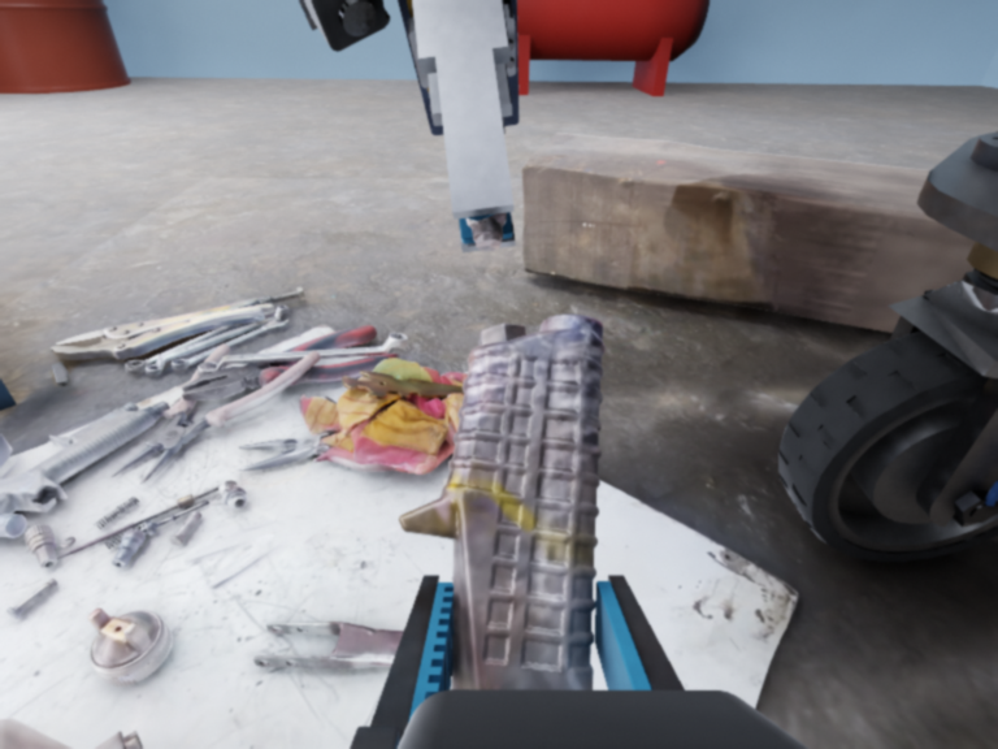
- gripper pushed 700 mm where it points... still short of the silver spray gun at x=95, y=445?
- no
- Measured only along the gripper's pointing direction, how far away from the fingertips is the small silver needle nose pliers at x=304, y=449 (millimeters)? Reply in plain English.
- 303 mm forward.
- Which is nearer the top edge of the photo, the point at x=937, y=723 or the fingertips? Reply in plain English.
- The fingertips are closer to the top edge than the point at x=937, y=723.
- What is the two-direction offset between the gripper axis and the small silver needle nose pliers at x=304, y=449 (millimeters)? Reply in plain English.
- To center the small silver needle nose pliers at x=304, y=449 on the tool axis, the gripper moves 163 mm left and 51 mm down.
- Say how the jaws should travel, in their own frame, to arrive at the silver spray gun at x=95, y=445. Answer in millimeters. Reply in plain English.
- The gripper should go 324 mm left, 45 mm down and 293 mm forward.
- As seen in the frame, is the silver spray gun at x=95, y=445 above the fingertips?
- Yes.
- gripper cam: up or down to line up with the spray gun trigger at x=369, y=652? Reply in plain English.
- Down, in its own frame.
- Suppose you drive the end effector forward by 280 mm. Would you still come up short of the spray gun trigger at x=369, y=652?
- no
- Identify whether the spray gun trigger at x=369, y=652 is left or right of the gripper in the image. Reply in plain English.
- My answer: left.
